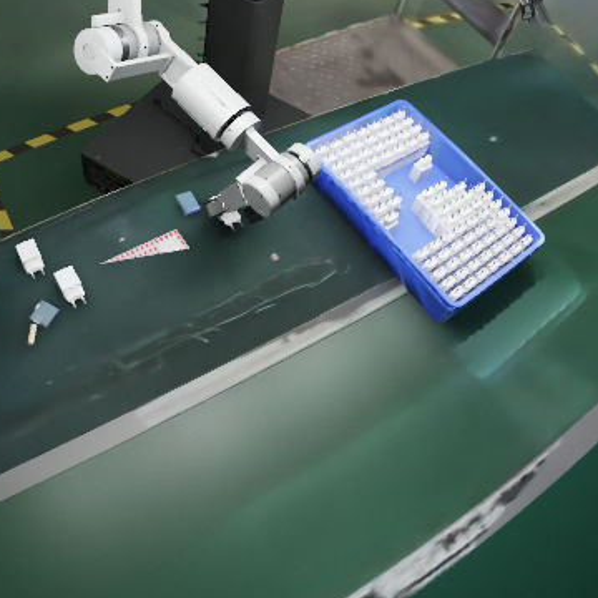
Relative to the camera, the spot at pixel 264,58 is deeper than the blue tray at 334,195 by 0.26 meters.
Taking the spot at pixel 467,570 as the reference, the spot at pixel 424,293 is farther away by 0.20 meters.
Along the camera's viewing axis, the spot at pixel 352,196 is 1.20 meters out.
Relative to the camera, the spot at pixel 369,171 sits at a depth of 1.27 meters.
The direct distance between the blue tray at 334,195 and the spot at pixel 424,293 works out to 0.27 meters.
